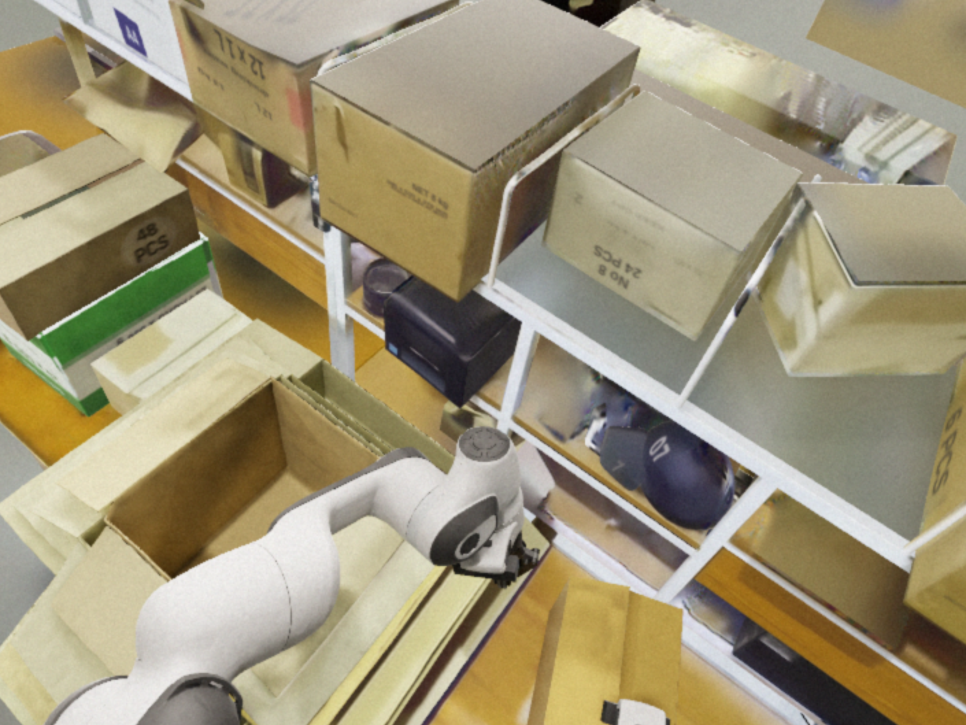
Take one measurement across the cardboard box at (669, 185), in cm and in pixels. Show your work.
Physical size ≈ 34.1 cm
Opposite edges: (611, 289), (706, 122)
Size in the image = √((706 − 611)² + (289 − 122)²) = 192 px
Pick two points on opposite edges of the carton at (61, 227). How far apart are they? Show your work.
Physical size ≈ 31.4 cm
Opposite edges: (26, 166), (102, 296)
Size in the image = √((102 − 26)² + (296 − 166)²) = 151 px
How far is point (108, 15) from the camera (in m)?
1.363
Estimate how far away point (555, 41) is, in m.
1.179
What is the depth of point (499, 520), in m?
0.931
